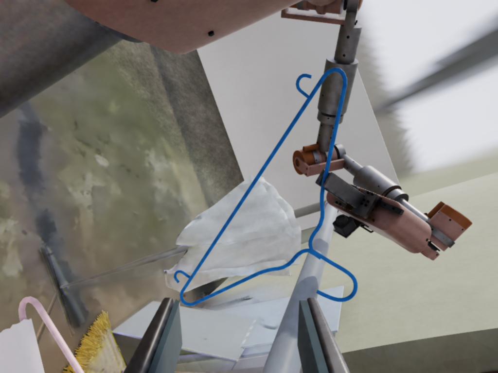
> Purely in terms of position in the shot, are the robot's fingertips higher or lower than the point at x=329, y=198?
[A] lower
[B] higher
[A] lower
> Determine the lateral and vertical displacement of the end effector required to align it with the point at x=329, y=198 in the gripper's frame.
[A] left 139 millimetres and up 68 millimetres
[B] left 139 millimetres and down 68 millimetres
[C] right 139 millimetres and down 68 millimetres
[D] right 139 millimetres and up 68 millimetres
[C] right 139 millimetres and down 68 millimetres
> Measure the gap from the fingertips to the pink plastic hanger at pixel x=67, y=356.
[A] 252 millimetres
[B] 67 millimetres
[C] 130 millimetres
[A] 252 millimetres
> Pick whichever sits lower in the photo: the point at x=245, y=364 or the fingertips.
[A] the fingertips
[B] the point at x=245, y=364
[B] the point at x=245, y=364
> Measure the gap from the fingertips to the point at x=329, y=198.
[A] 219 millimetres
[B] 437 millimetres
[B] 437 millimetres
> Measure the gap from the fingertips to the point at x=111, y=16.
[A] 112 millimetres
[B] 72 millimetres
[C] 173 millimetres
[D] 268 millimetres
[D] 268 millimetres
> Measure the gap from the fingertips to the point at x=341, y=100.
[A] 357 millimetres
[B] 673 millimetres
[A] 357 millimetres
